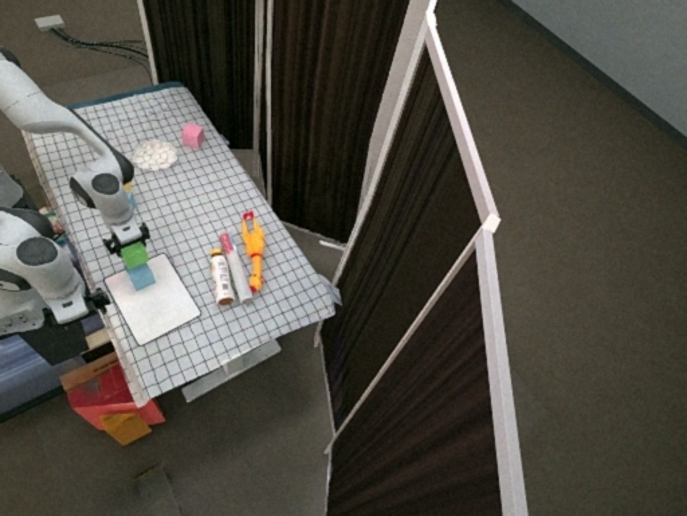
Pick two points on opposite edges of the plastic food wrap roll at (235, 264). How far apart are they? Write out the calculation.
Real size ≈ 29.3 cm
Endpoints: (224, 232), (248, 303)
Size in the image = sqrt((248 - 224)^2 + (303 - 232)^2) = 75 px
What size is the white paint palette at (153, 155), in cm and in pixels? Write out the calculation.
Real size ≈ 16.4 cm
Endpoints: (134, 155), (175, 155)
Size in the image = 175 - 134 = 41 px
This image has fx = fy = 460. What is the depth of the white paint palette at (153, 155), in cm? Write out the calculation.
Depth = focal length * real size / size in the image = 460 * 16.4 / 41 = 184.0 cm
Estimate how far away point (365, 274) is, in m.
1.452
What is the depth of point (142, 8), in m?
1.929
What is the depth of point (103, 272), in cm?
162.1
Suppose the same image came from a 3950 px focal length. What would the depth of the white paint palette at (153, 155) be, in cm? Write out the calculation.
Depth = focal length * real size / size in the image = 3950 * 16.4 / 41 = 1580.0 cm
